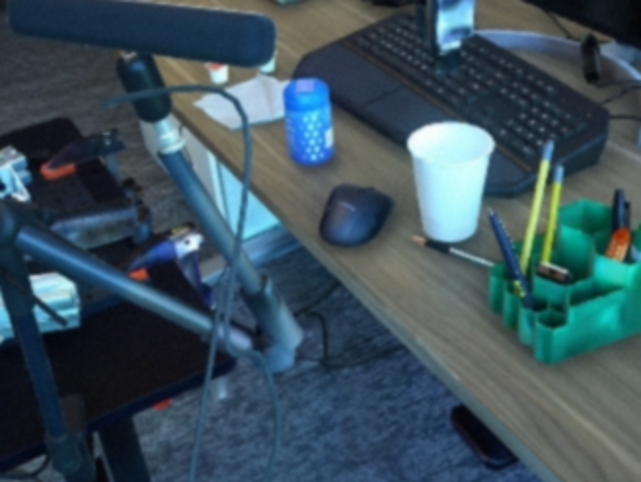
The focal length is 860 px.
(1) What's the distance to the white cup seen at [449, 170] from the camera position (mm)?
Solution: around 868mm
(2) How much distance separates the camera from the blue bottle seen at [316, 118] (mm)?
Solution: around 1044mm
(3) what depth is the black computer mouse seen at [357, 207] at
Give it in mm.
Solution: around 939mm
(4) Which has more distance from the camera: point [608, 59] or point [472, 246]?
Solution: point [608, 59]
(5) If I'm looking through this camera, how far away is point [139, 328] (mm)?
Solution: around 848mm
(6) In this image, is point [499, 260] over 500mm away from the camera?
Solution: yes
